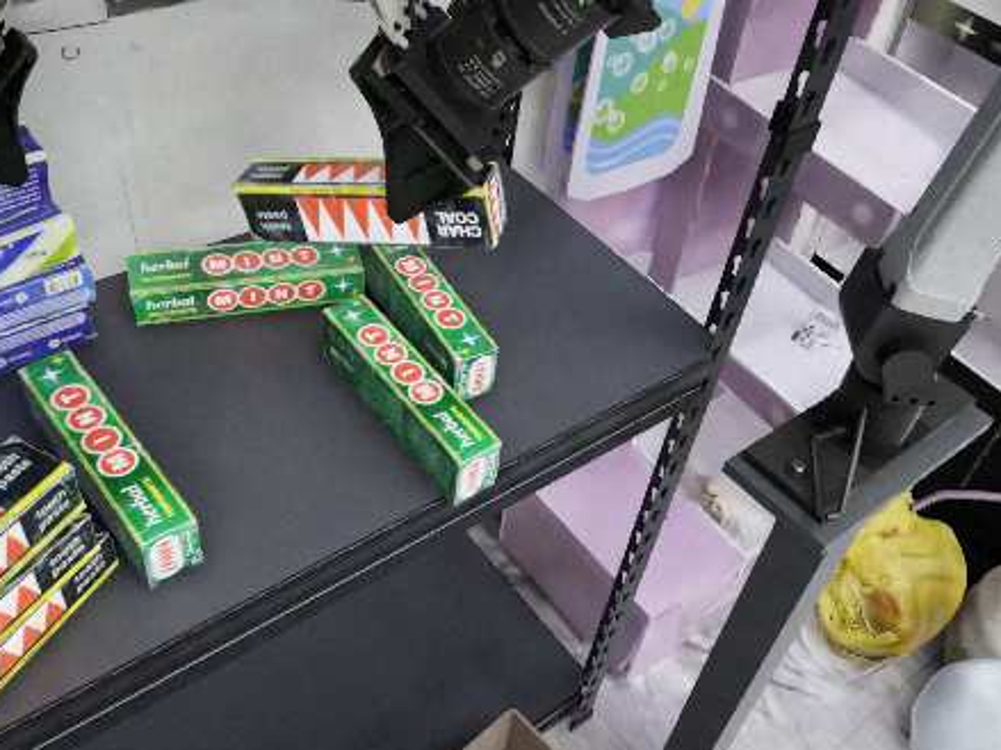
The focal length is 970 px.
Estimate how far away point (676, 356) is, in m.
0.838
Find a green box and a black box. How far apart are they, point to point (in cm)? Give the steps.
Green box: at (96, 457), depth ≈ 63.1 cm
Black box: at (281, 208), depth ≈ 67.6 cm
Gap in the image plane ≈ 20.3 cm
Depth gap = 67.6 - 63.1 = 4.5 cm
Total distance = √(gap in the image plane² + depth gap²) = √(20.3² + 4.5²) = 20.8 cm
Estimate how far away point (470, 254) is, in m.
0.900
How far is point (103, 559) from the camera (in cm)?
61.4
